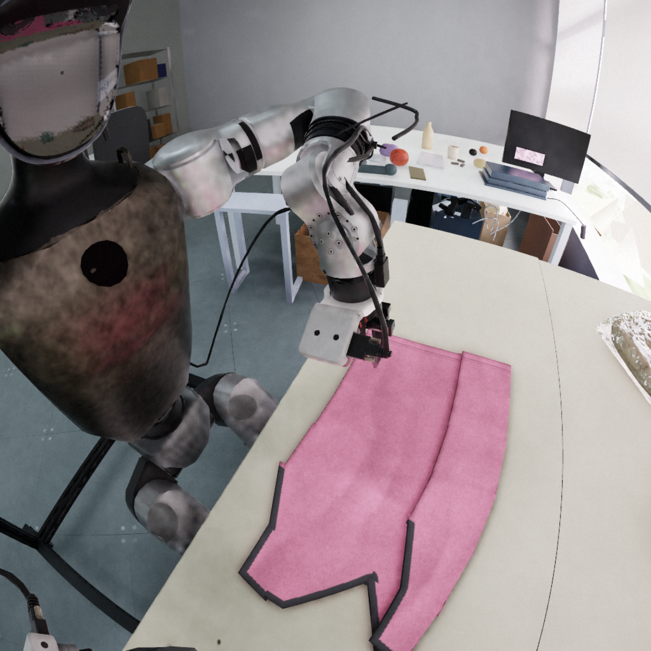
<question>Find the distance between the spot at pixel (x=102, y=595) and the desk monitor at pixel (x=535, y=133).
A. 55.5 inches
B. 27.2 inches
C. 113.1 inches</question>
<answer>C</answer>
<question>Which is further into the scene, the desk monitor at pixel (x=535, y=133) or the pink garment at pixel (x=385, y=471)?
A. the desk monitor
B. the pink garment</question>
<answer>A</answer>
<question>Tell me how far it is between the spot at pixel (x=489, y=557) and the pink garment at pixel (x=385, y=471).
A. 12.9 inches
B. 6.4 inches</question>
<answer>B</answer>
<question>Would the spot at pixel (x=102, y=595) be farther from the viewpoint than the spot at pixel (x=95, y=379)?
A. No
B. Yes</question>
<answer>B</answer>
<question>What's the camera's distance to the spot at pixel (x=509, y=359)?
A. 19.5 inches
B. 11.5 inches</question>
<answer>A</answer>
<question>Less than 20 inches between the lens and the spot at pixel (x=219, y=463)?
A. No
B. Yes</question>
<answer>A</answer>
